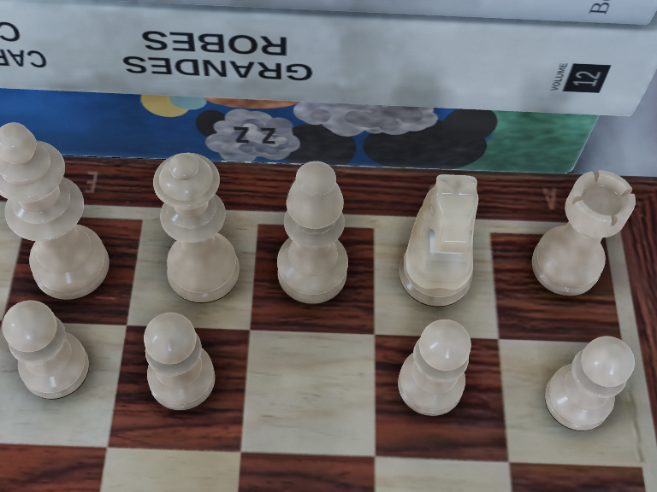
Operator: Find the depth of the white queen @ (192, 200). (in inches)
Robot: 7.1
Operator: The fashion book @ (577, 70): less than 6 inches from camera? Return a boolean.
Robot: false
Operator: Work out how far the white knight @ (431, 270) is from the surface at (78, 198). (in inches)
Robot: 3.3
Operator: What is the depth value of the white king @ (36, 172) in inches?
Robot: 7.0
Operator: What distance is there between the white queen @ (192, 200) and the white bishop @ (309, 254) in inches?
Robot: 1.4
Operator: What's the z-distance of the white knight @ (431, 270) from the camera in inches?
Robot: 8.1
Operator: What is the Euclidean distance between the white king @ (36, 172) and the fashion book @ (577, 70) in inches?
Robot: 5.5
